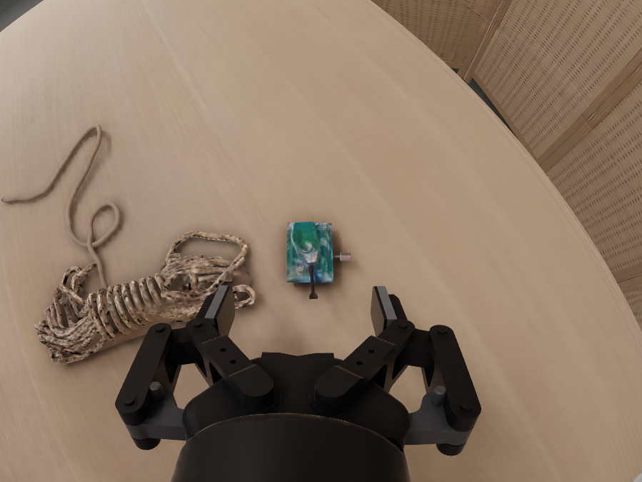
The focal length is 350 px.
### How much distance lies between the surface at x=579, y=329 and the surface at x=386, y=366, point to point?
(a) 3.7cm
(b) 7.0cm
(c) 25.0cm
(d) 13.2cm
(c)

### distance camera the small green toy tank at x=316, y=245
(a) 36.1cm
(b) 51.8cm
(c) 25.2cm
(c)

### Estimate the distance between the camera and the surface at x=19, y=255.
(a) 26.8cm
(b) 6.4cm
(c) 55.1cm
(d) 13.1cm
(a)

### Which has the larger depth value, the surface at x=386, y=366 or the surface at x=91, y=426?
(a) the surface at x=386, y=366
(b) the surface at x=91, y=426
(b)

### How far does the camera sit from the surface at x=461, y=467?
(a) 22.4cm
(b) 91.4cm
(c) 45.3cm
(a)

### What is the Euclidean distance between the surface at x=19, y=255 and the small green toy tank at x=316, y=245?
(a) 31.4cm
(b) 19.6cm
(a)

